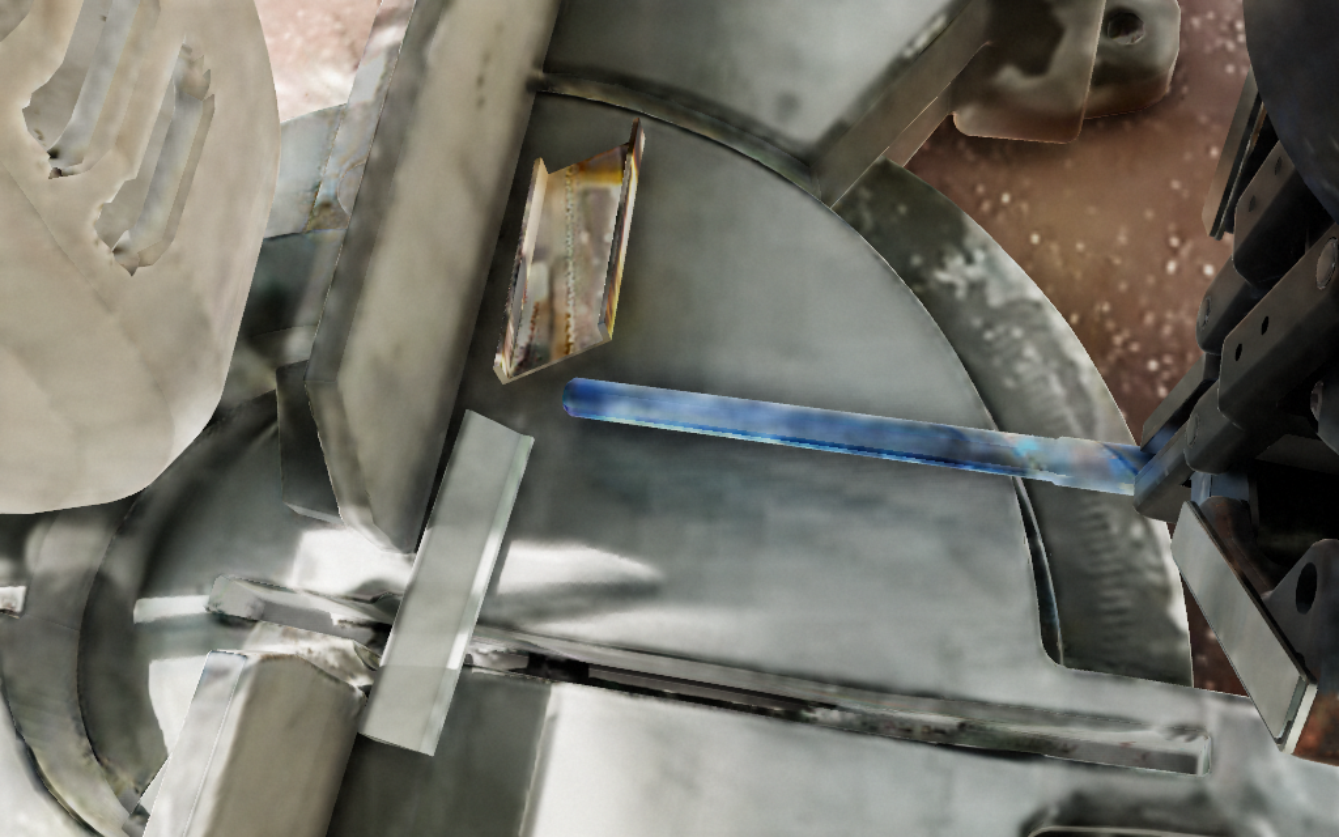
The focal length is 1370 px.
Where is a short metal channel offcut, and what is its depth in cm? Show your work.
Location: (549, 327)
Endpoints: (519, 241), (624, 261)
Apparent span = √((624 − 519)² + (261 − 241)²) = 107 px
True span ≈ 2.3 cm
Depth = focal length × true span ÷ apparent span = 1370 × 2.3 ÷ 107 = 29.4 cm
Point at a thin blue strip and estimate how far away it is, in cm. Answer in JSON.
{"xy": [960, 449], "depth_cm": 25.5}
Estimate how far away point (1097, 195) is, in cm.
38.1
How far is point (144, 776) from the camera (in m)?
0.268
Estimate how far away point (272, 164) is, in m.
0.119
